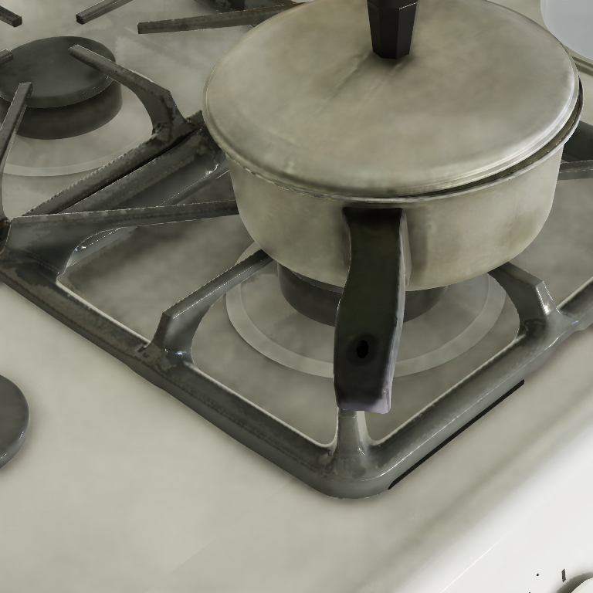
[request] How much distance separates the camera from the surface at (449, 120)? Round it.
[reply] About 67 centimetres.
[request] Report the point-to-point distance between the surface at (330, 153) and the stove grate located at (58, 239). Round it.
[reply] About 16 centimetres.
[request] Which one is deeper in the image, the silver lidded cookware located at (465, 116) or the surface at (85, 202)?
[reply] The surface at (85, 202).
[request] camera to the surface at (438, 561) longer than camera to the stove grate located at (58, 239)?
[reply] No.
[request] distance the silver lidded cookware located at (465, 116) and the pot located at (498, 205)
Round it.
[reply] About 4 centimetres.
